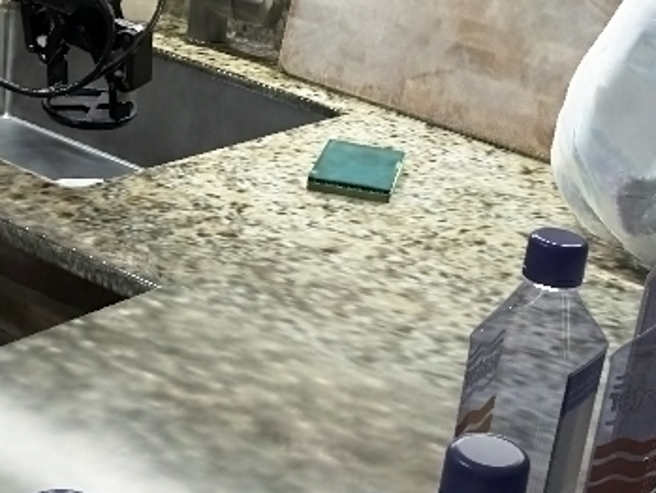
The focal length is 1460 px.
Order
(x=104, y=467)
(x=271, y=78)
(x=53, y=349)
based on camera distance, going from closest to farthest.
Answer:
(x=104, y=467) → (x=53, y=349) → (x=271, y=78)

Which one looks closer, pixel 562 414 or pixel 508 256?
pixel 562 414

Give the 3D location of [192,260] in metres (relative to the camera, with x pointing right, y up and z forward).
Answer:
(-0.103, -0.011, 1.119)

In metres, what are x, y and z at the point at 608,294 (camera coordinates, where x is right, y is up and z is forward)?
(0.221, -0.038, 1.155)

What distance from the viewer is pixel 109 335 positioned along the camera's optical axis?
0.98 m

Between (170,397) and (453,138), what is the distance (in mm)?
655

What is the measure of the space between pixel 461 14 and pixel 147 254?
523mm

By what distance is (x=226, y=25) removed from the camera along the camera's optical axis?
1715 millimetres

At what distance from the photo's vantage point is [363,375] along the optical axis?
973mm

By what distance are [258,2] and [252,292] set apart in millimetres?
644

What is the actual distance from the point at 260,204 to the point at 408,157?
22.2cm

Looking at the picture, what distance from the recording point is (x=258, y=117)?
5.257ft

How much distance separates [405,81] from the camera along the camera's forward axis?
153.4 cm

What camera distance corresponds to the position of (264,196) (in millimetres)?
1268

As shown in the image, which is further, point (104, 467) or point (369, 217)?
point (369, 217)

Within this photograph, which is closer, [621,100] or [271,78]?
[621,100]

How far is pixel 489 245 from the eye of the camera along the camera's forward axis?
1.22m

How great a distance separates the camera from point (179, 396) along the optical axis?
917 mm

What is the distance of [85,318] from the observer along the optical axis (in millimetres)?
1003

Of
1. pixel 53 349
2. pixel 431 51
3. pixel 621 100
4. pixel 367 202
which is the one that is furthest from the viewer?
pixel 431 51

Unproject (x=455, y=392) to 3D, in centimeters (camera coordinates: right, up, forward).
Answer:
(8.5, -9.6, 96.6)

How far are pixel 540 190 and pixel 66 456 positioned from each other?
0.66 metres

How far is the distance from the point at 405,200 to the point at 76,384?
466mm
